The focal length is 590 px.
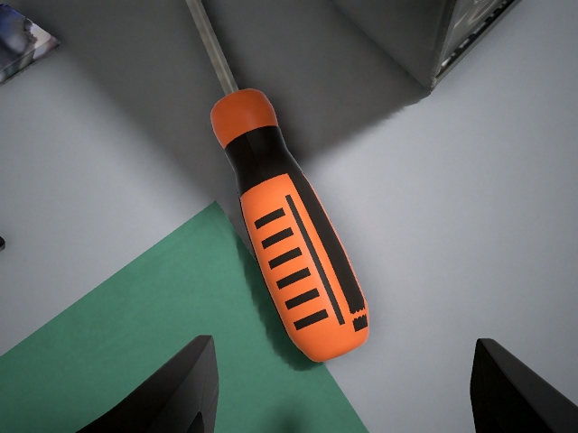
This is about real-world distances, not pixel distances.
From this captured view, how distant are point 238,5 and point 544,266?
0.158 m

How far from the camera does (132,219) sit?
0.243 metres

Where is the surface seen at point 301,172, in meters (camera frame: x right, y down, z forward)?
(0.004, -0.016, 0.215)

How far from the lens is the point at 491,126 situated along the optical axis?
0.225 m

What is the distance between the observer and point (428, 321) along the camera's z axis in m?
0.223

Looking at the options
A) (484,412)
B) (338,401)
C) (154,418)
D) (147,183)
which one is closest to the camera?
(154,418)

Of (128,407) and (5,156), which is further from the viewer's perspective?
(5,156)

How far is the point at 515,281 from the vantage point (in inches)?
8.63

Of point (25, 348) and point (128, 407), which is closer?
point (128, 407)

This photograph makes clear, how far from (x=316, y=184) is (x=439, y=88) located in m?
0.060

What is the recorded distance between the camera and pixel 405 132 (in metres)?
0.230

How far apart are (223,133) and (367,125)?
57mm

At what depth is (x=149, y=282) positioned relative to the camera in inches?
9.35

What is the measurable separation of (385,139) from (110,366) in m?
0.142

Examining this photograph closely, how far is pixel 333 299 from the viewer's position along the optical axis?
197 millimetres

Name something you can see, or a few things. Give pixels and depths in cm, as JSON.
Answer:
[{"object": "orange screwdriver", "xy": [254, 152], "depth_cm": 21.3}]

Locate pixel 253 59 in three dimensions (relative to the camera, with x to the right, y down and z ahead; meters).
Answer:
(-0.015, -0.064, 0.241)

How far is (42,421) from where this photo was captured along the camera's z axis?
0.239 meters
